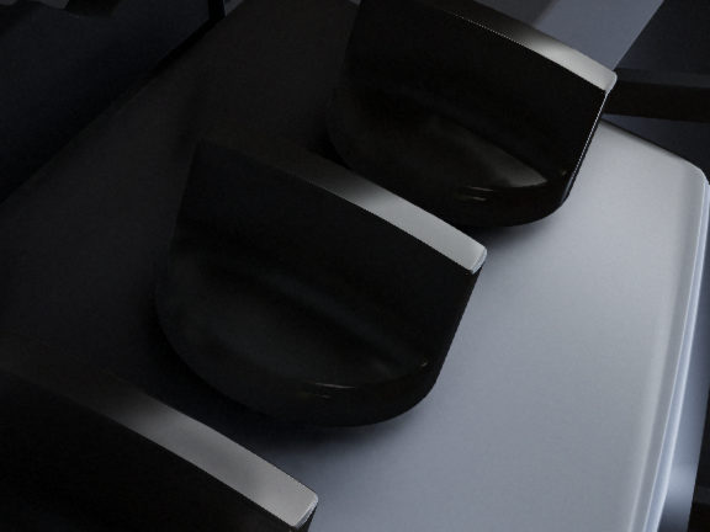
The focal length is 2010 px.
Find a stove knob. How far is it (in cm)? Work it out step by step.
Position in the image: (280, 290)
Endpoints: (170, 235), (449, 347)
Apparent size = sqrt((449 - 170)^2 + (347 - 235)^2) = 301 px
Real size: about 5.1 cm
Distance from the camera = focal length * real size / apparent size = 2010 * 5.1 / 301 = 34.1 cm
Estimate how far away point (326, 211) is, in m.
0.324
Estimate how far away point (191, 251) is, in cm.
33.7
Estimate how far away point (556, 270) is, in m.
0.380
